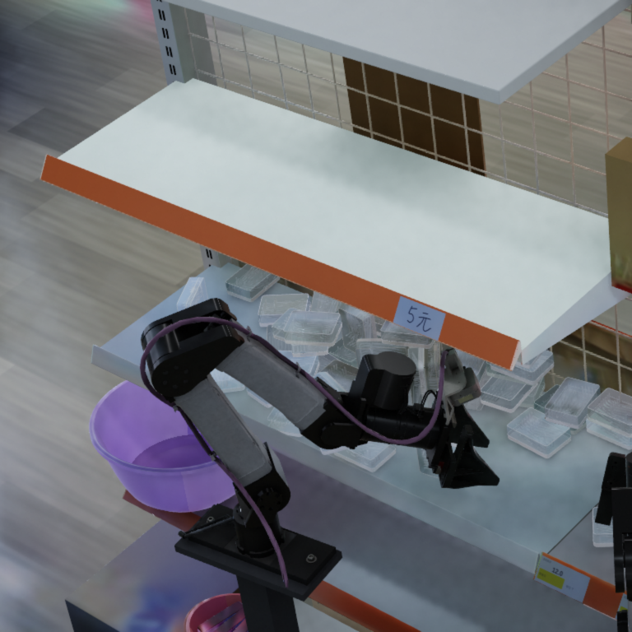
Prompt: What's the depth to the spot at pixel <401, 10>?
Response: 2.47 m

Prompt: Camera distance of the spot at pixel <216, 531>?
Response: 2.82 m

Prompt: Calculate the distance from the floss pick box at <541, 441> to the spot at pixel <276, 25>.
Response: 0.78 m

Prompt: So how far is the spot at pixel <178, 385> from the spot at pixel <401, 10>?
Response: 0.56 m

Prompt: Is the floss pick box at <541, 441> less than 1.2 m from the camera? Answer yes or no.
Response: No

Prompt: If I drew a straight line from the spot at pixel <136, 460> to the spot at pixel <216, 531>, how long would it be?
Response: 0.65 m

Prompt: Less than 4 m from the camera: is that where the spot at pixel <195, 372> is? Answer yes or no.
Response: Yes

